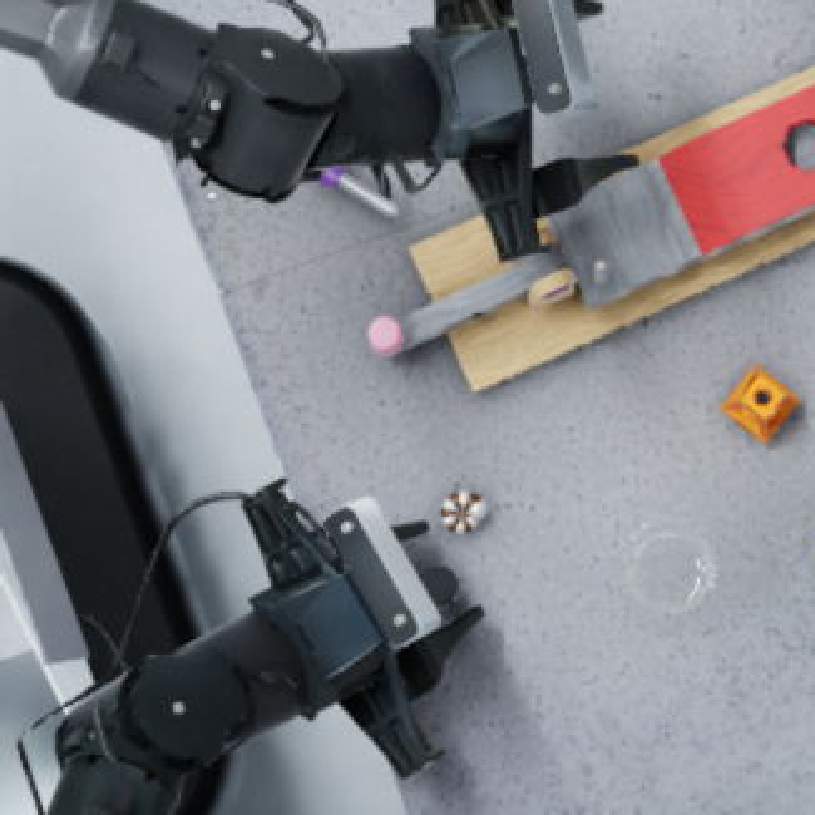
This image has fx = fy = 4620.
<question>is the clear beaker at pixel (x=670, y=583) thinner than 0.35 ft across</question>
<answer>Yes</answer>
<question>Tell me if the derrick at pixel (x=763, y=420) is wider than 0.22 ft.</question>
<answer>No</answer>
